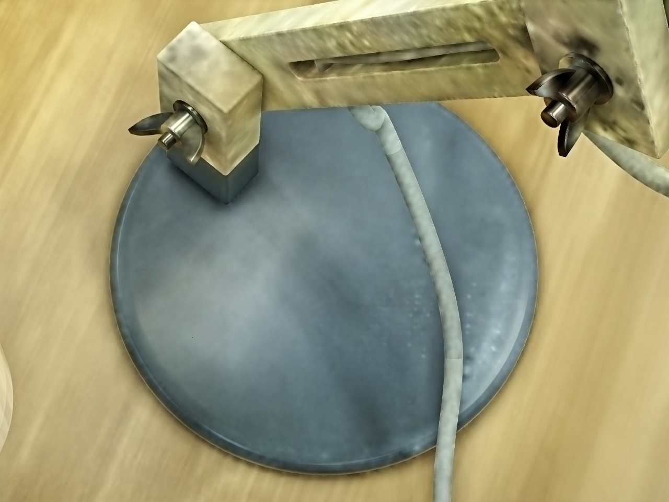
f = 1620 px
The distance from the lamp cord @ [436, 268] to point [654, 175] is 13.5 cm.
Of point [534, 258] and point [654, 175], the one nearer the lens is point [654, 175].
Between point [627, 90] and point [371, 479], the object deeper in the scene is point [371, 479].
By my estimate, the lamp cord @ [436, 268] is 51.8 cm from the camera.
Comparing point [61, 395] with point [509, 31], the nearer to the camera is point [509, 31].
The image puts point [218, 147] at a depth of 52.6 cm.
